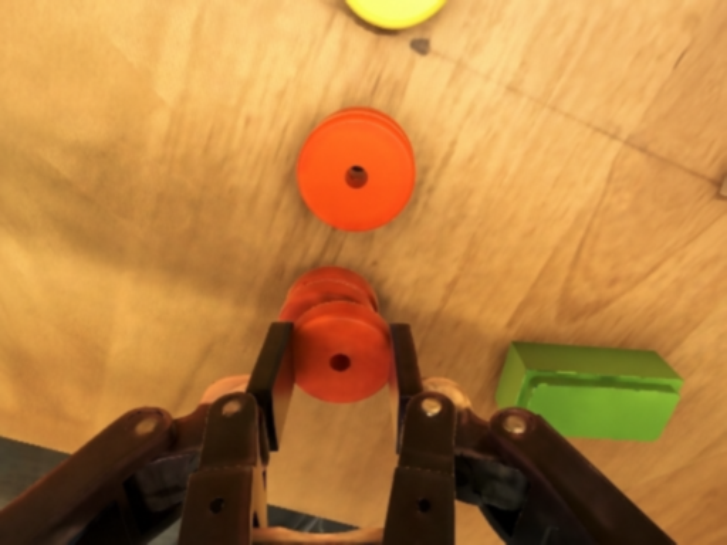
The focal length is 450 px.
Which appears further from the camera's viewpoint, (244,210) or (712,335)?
(712,335)

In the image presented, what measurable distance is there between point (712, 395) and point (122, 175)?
0.266 m

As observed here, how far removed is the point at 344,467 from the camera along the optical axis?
225 mm

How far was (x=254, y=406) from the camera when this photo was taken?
0.106 m

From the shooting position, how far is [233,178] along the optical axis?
0.158 m

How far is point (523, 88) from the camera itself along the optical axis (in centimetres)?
14.5

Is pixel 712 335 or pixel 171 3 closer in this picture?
pixel 171 3

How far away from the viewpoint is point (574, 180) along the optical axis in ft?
0.522

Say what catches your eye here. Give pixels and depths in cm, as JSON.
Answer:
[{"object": "red token", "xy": [327, 196], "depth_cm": 14.0}, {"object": "orange disc", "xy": [351, 372], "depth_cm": 14.9}, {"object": "green brick", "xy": [615, 399], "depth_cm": 17.3}]

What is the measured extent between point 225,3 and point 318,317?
99 mm

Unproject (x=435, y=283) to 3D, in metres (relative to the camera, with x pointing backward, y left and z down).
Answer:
(-0.177, -0.029, 0.004)

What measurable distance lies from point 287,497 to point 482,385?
120 millimetres

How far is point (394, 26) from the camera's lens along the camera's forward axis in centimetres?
12.8

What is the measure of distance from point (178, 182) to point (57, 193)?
0.145 ft

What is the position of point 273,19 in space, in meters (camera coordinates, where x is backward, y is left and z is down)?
(-0.136, 0.028, -0.077)

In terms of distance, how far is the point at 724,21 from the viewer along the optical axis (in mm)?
137

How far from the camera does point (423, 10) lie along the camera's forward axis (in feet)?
0.413

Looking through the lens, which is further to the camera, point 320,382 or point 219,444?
point 320,382
